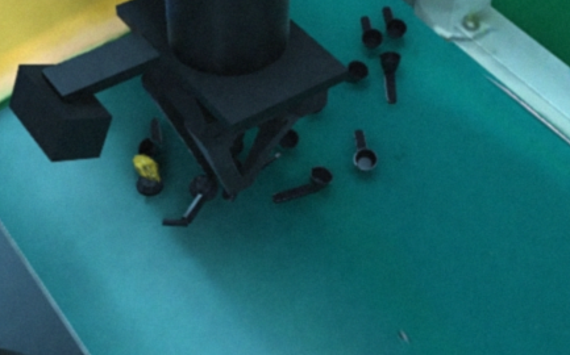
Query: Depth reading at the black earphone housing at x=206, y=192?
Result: 20.1 inches
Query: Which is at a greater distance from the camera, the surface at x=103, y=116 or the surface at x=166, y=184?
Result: the surface at x=166, y=184
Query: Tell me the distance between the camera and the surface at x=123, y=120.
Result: 22.5 inches
